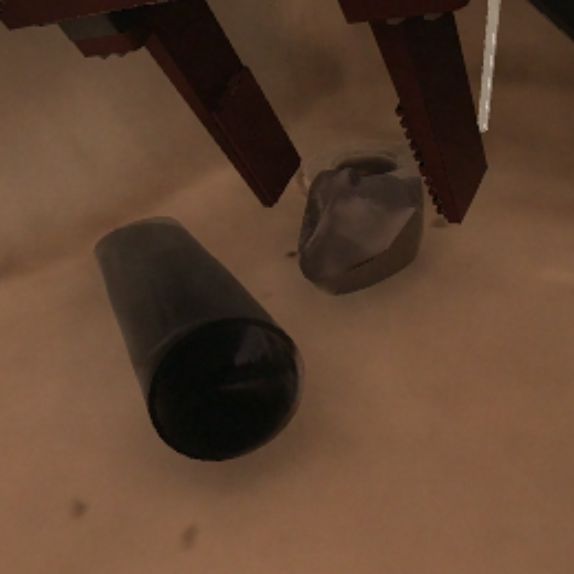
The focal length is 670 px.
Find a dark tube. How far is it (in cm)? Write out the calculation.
Pixel: (179, 319)
Edges: (130, 358), (266, 311)
Apparent size = sqrt((266 - 130)^2 + (358 - 311)^2) = 144 px
Physical size ≈ 3.2 cm
Depth = focal length * physical size / apparent size = 670 * 3.2 / 144 = 14.9 cm
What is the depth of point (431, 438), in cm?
15.8
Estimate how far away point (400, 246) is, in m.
0.209
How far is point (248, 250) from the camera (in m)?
0.241
